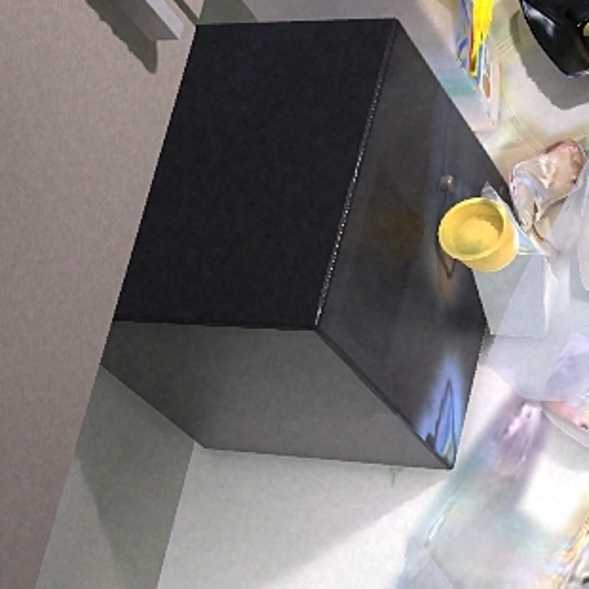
1. what depth is the surface at (392, 401) at
[m]
1.57 m.
2. Work out how far the surface at (293, 145) is from the surface at (392, 401). [m]
0.24 m.
3. i need the depth for the surface at (426, 162)
[m]
1.60 m.
4. What distance is the surface at (350, 360) from the camera at? [m]
1.49 m.
5. Determine whether the surface at (293, 145) is positioned at a distance of less than 3 m from the camera.
Yes.
